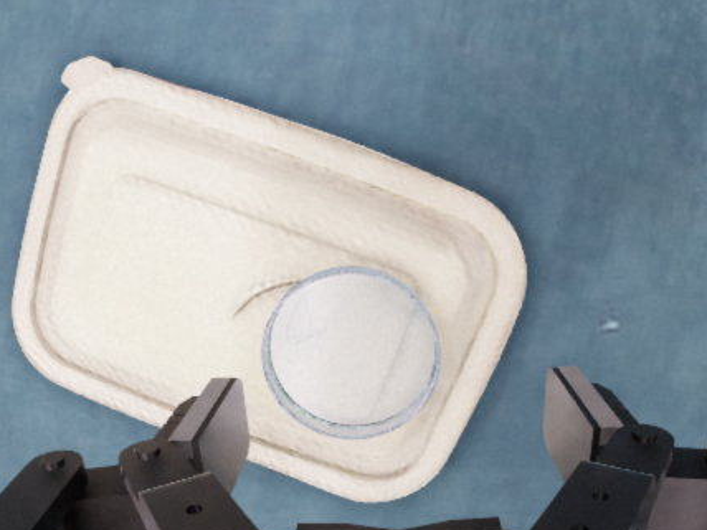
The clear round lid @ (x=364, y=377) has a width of 63 mm.
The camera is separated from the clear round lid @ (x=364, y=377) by 210 mm.
